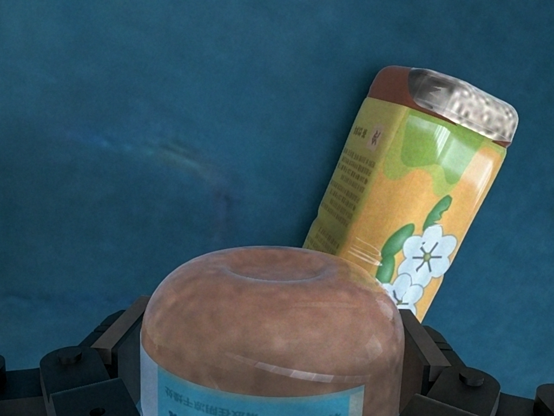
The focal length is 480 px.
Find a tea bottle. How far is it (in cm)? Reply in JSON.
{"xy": [421, 134], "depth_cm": 19.4}
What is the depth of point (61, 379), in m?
0.10
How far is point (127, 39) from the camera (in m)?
0.20
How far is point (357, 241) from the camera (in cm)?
20.8
